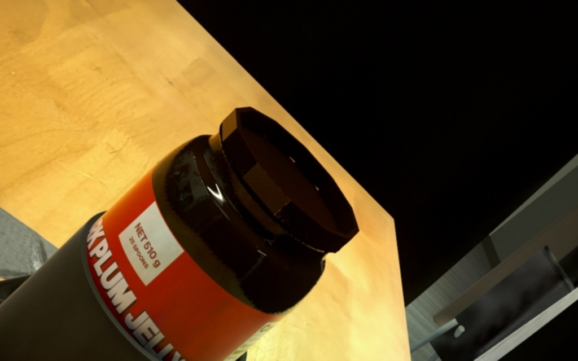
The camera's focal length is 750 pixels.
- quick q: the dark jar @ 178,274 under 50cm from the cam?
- yep
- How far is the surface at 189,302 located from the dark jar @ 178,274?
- about 1.0cm
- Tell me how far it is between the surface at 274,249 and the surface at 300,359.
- about 25.3cm
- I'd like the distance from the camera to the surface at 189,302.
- about 23.9cm
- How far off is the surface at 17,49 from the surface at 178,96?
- about 18.1cm
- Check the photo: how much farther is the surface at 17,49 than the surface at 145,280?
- about 23.6cm
